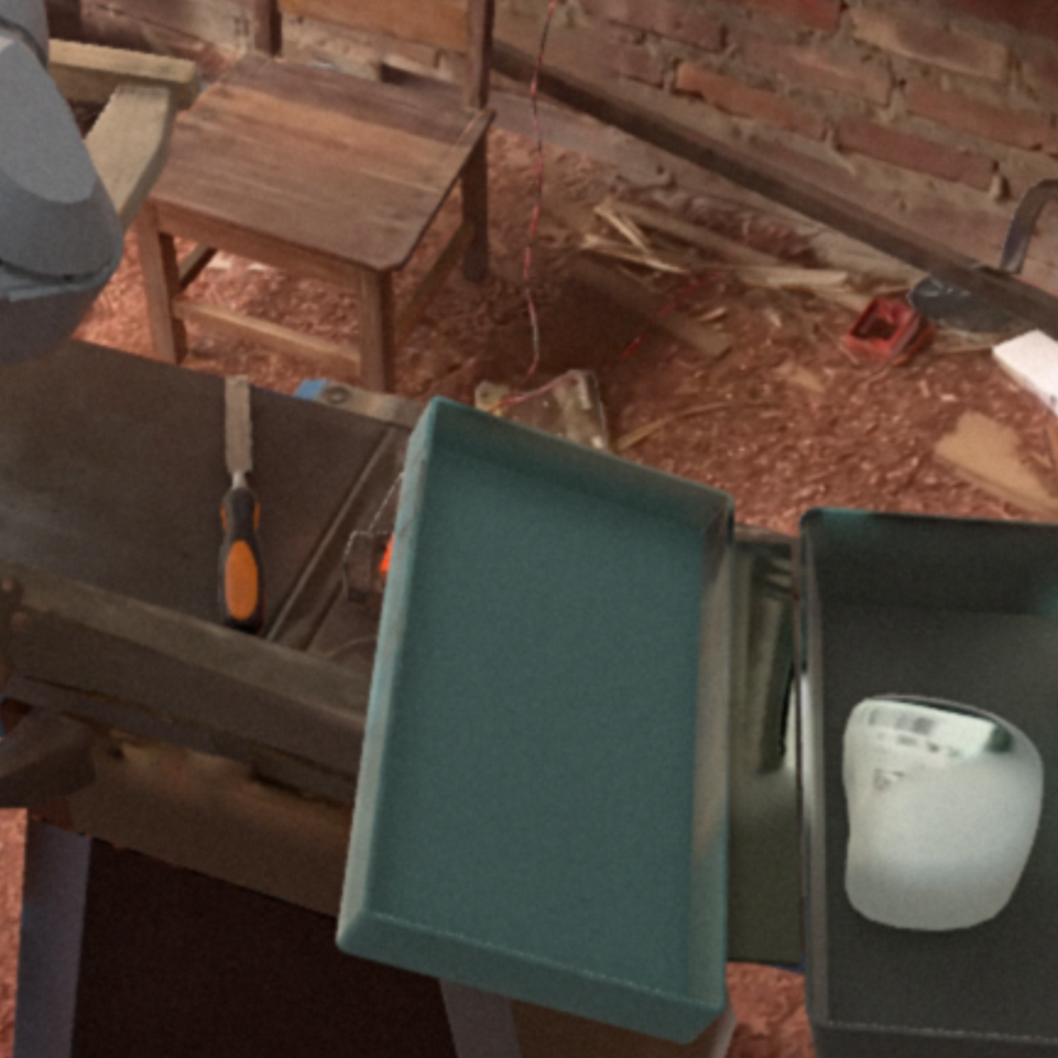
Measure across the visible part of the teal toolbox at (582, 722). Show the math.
Real size ≈ 27.2 cm
Edges: (369, 692), (795, 753)
Apparent size = √((795 − 369)² + (753 − 692)²) = 430 px
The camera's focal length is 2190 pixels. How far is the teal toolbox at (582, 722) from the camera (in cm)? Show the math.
Distance = focal length × real size ÷ apparent size = 2190 × 27.2 ÷ 430 = 138.5 cm
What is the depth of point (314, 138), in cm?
278.3
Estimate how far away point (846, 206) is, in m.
2.810
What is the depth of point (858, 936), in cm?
139.4
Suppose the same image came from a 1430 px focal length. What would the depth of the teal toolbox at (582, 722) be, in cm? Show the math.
Distance = focal length × real size ÷ apparent size = 1430 × 27.2 ÷ 430 = 90.5 cm
